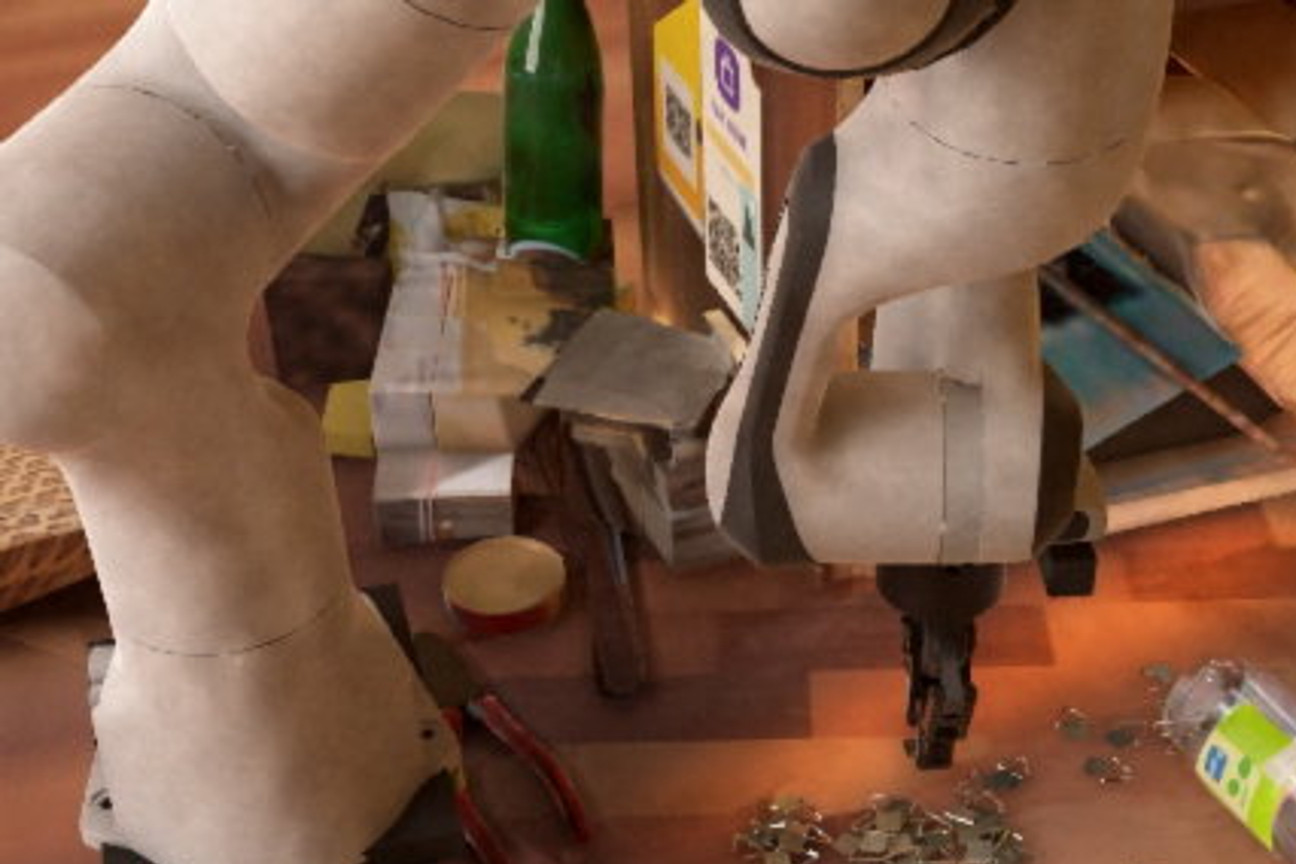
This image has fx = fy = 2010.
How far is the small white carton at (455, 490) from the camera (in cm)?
137.2
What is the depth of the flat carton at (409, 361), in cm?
147.4
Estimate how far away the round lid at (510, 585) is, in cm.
132.9
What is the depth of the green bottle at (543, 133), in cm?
144.4
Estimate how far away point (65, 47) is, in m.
2.073
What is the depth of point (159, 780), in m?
0.944
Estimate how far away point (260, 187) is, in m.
0.802
